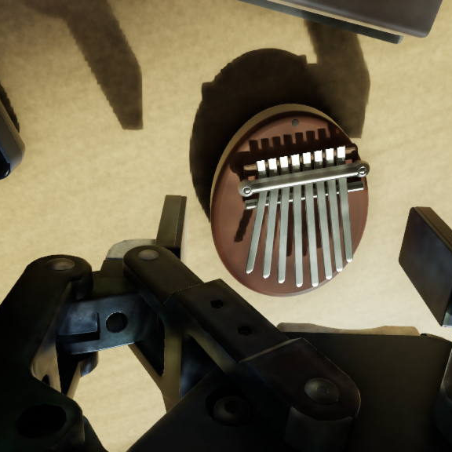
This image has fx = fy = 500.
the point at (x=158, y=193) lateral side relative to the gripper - Left.
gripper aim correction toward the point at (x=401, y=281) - 51mm to the right / 40mm down.
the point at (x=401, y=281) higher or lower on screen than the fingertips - Lower.
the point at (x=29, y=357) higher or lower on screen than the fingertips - Lower.
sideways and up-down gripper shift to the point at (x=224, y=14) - 22mm to the left / 64mm up.
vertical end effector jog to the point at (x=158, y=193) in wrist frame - 2mm up.
